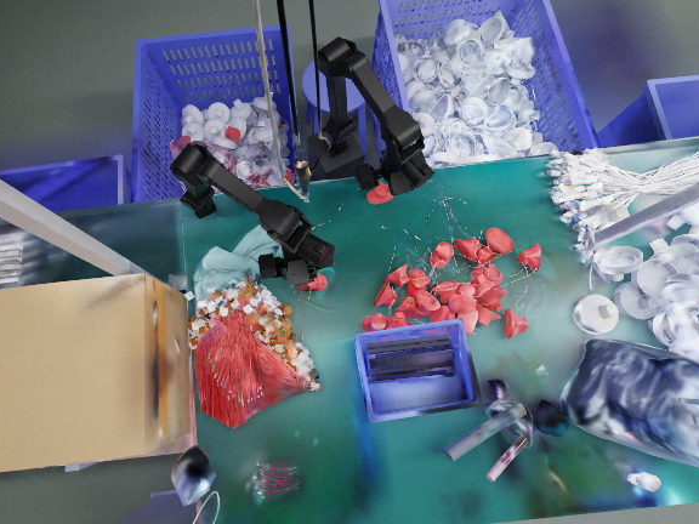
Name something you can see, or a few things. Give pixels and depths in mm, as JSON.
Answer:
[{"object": "blue basket", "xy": [391, 10], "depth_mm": 1769}, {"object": "large carton", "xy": [98, 372], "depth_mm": 841}]

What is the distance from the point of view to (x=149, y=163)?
1.528 meters

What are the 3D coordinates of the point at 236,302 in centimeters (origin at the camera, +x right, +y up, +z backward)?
(-31.1, -11.1, -109.9)

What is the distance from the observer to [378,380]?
1.071m

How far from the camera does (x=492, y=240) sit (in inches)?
48.56

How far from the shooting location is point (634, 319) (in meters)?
1.234

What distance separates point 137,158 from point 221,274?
0.623 metres

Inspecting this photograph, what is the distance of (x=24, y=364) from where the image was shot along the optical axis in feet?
2.739

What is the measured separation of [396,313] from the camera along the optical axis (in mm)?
1159

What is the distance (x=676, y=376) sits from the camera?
41.82 inches

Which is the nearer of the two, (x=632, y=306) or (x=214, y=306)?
(x=214, y=306)

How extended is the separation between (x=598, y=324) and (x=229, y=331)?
99.5 cm

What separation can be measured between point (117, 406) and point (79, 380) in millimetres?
104

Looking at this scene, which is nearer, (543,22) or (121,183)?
(121,183)

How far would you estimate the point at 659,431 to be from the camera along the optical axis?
3.350ft

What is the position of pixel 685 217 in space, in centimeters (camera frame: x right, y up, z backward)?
(92.1, 12.3, -125.7)

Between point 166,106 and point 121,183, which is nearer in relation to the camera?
point 121,183

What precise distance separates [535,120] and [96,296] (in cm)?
181.7
